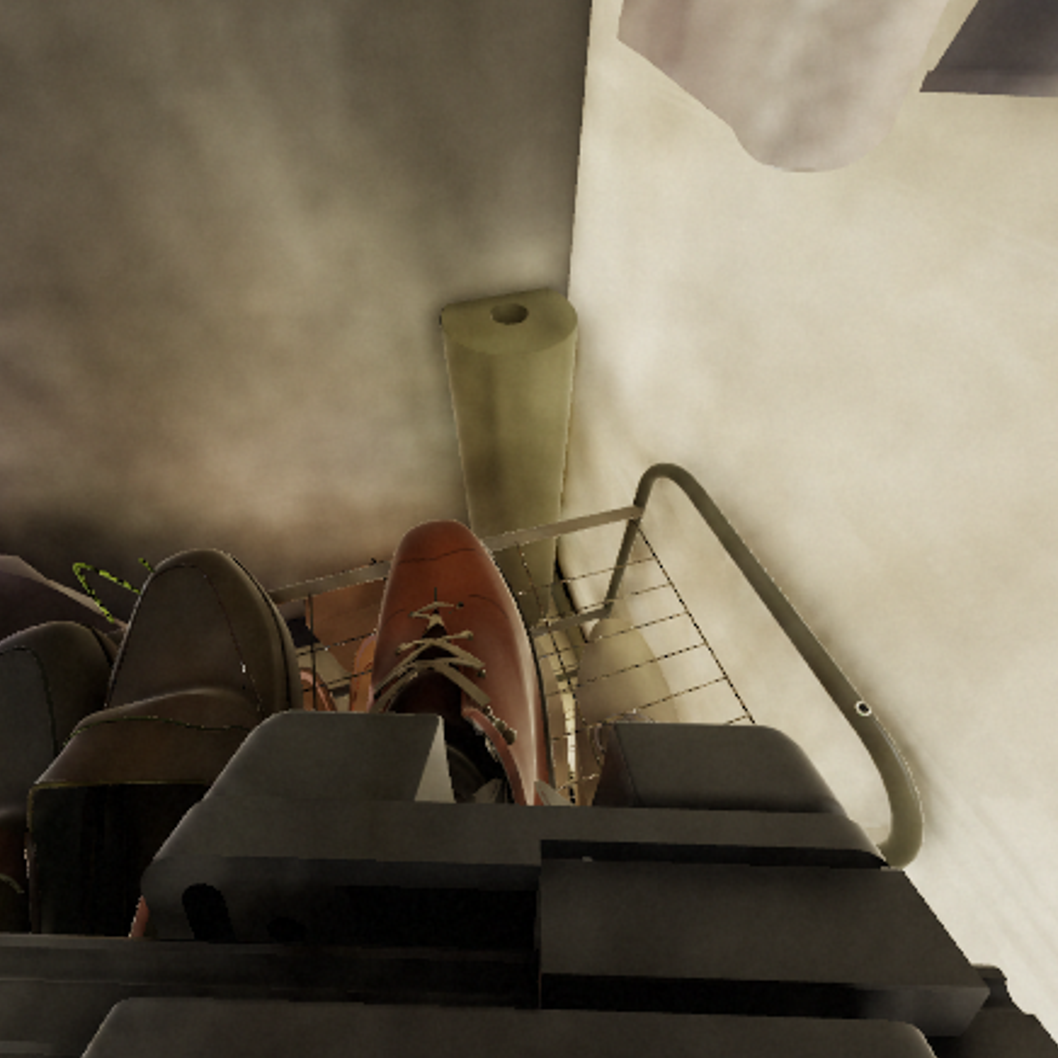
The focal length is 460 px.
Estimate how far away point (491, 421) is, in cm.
49.9
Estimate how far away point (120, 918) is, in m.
0.222
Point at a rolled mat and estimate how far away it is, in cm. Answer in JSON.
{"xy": [515, 343], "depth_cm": 44.4}
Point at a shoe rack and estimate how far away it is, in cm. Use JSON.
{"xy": [896, 777], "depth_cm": 22.4}
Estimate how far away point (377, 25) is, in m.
0.323
